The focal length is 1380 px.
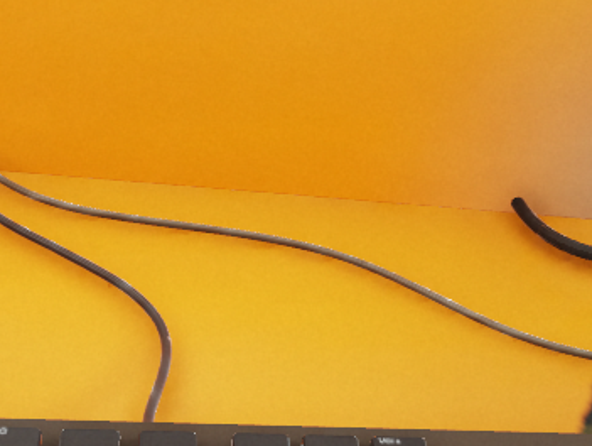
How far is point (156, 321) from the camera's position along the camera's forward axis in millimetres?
455

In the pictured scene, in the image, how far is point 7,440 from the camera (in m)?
0.36

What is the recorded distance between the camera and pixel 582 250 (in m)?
0.51

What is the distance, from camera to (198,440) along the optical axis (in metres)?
0.37

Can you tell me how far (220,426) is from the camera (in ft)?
1.24
